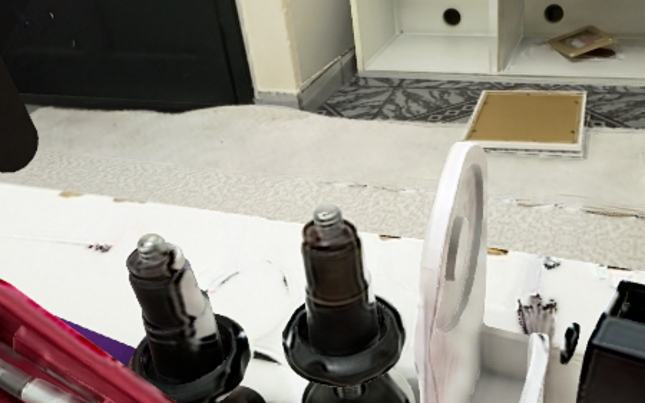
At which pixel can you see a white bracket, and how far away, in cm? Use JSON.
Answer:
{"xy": [476, 364], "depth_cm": 23.2}

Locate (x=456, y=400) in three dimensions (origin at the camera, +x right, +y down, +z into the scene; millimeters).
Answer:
(43, 64, 209)

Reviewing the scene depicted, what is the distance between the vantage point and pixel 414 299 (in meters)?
0.285

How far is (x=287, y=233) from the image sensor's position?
34.0cm

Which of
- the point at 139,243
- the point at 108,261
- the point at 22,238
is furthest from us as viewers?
the point at 22,238

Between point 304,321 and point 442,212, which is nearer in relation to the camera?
point 442,212

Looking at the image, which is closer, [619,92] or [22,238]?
[22,238]

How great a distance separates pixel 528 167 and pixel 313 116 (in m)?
0.582

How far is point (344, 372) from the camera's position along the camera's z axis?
0.199 m

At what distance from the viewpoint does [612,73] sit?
1.656 meters

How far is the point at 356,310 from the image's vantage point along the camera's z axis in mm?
203

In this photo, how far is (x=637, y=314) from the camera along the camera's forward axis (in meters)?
0.170

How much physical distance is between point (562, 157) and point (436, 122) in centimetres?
33.0

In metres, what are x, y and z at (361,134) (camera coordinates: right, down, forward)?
(0.094, -0.158, 1.580)

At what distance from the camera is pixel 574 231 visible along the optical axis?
1.142m

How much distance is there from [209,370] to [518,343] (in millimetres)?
103

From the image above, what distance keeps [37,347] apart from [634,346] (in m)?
0.154

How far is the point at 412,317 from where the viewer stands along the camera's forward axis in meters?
0.275
